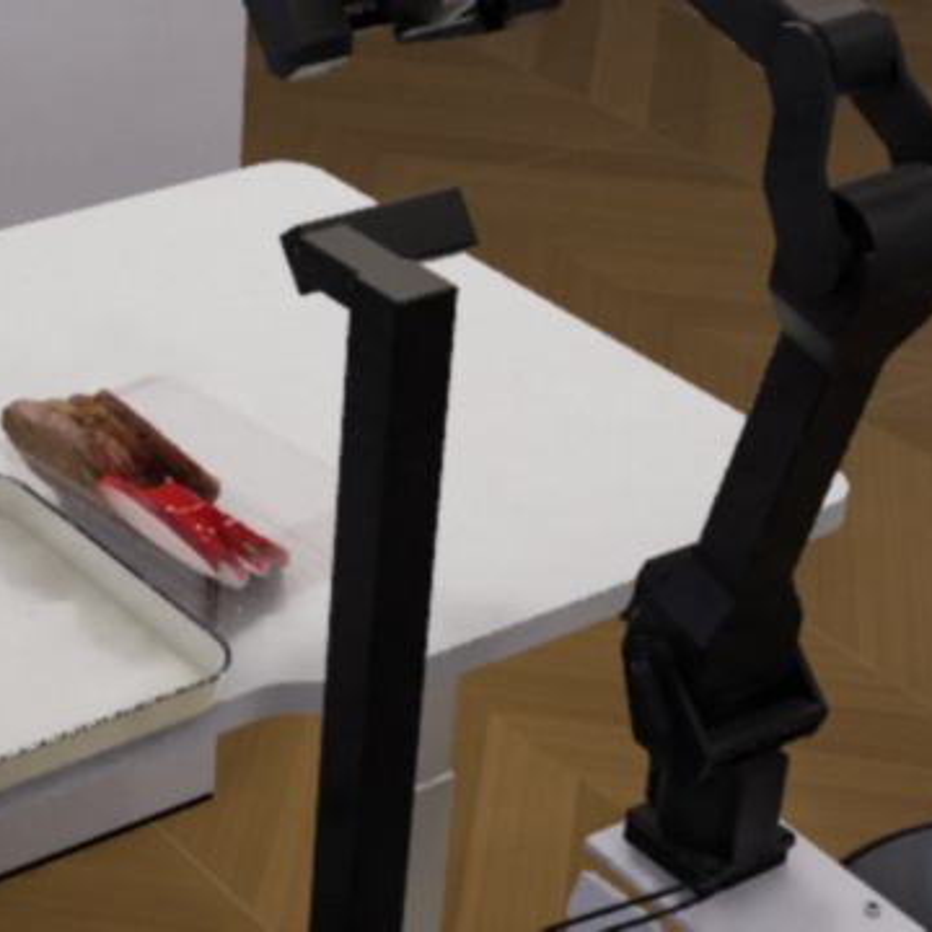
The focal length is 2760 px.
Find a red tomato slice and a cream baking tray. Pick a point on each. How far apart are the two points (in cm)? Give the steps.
Red tomato slice: pixel (177, 529), depth: about 151.2 cm
Cream baking tray: pixel (1, 503), depth: about 164.5 cm
Offset in the image plane: about 10.5 cm
Depth offset = 164.5 - 151.2 = 13.3 cm
Distance = sqrt(offset in the image plane^2 + depth offset^2) = sqrt(10.5^2 + 13.3^2) = 16.9 cm
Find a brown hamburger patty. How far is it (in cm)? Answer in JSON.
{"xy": [53, 446], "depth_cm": 158.5}
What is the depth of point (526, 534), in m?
1.654
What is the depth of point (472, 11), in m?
1.465
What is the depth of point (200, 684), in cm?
145.6
